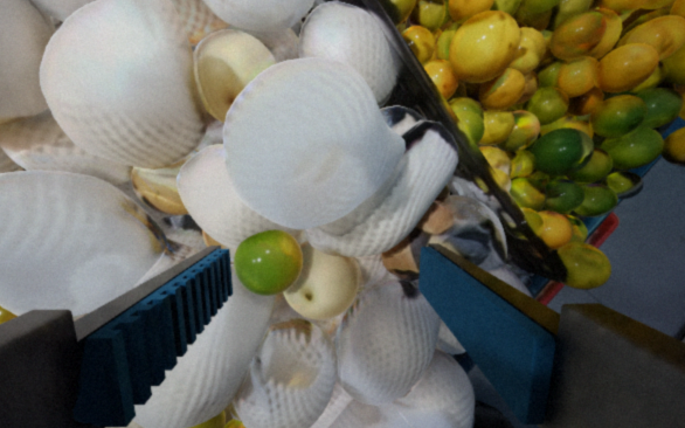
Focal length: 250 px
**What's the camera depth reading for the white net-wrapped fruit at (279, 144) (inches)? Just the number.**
4.6

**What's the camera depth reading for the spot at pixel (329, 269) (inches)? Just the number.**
9.1

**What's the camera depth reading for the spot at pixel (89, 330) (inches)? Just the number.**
1.5

